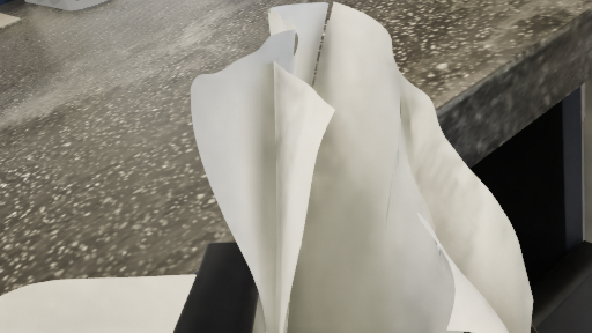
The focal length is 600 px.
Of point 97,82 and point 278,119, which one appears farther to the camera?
point 97,82

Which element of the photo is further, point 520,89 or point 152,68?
point 152,68

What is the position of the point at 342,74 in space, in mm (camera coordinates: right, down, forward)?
(10, -20, 133)

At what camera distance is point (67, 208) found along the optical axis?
227 mm

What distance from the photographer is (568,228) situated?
382 millimetres

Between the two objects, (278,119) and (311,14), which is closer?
(278,119)

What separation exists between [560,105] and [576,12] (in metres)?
0.084

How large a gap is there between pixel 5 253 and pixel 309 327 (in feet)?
0.462

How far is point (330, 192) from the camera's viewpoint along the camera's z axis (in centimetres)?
13.5

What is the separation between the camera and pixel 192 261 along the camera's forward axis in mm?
179

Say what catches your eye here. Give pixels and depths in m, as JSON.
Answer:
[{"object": "bent white paper", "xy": [361, 180], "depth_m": 0.111}]

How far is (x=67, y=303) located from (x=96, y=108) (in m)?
0.190

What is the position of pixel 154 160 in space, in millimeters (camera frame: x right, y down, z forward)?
(-58, -3, 244)

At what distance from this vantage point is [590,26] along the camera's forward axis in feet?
0.872

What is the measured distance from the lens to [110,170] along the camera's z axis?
246 millimetres

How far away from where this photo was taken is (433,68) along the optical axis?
0.251 metres

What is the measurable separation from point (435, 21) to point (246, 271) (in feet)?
0.843

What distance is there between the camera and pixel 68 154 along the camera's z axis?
10.68 inches
